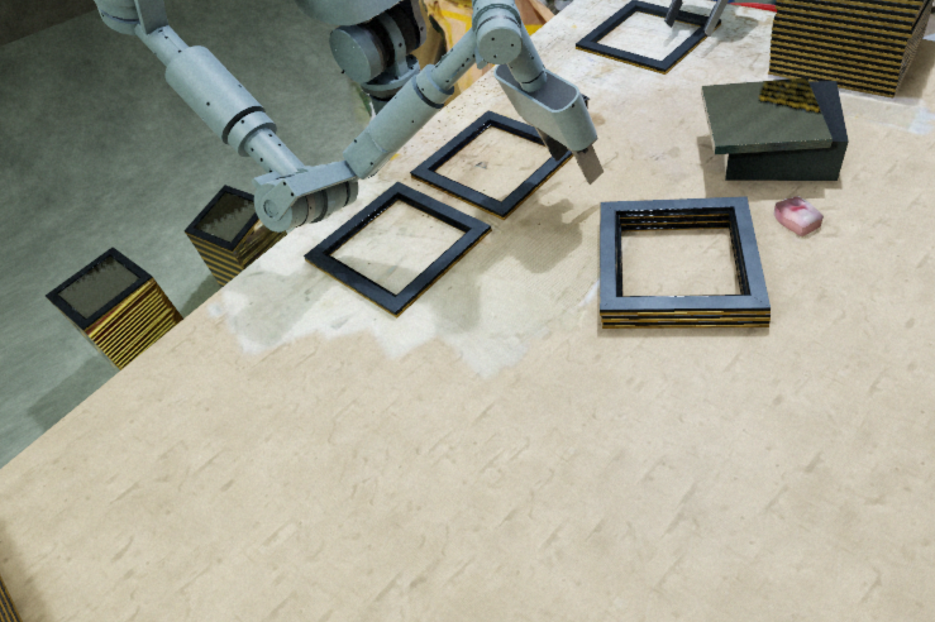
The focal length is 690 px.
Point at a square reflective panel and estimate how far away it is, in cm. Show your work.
Position in the image: (734, 118)
Edge pixels: (708, 116), (819, 109)
Size in pixels = √((819 − 708)² + (116 − 109)²) = 111 px
Actual size ≈ 15.9 cm
Distance = focal length × actual size ÷ size in pixels = 690 × 15.9 ÷ 111 = 98.8 cm
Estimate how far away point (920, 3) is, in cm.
103.0
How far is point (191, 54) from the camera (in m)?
0.936
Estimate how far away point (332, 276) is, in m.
1.036
